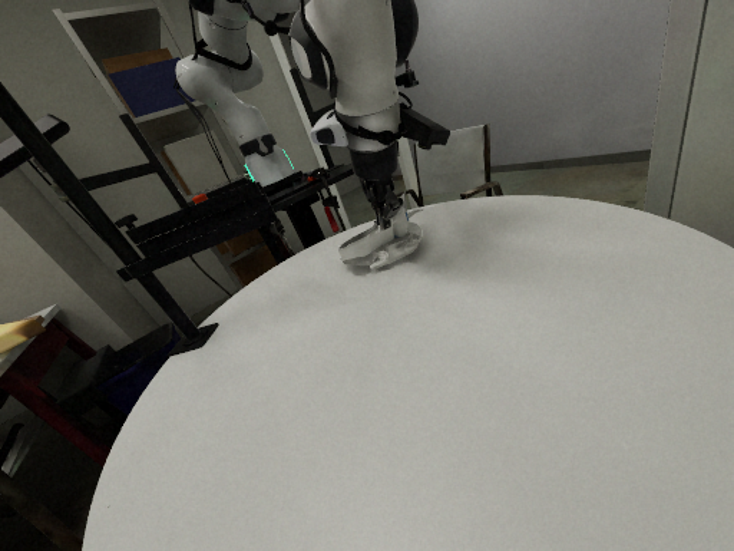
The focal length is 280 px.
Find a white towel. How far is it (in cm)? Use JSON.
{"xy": [360, 250], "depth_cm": 58.9}
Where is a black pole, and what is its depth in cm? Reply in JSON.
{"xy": [55, 165], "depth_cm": 43.0}
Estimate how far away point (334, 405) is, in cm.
33.7
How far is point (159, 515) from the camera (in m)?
0.293
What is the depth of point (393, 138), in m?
0.394
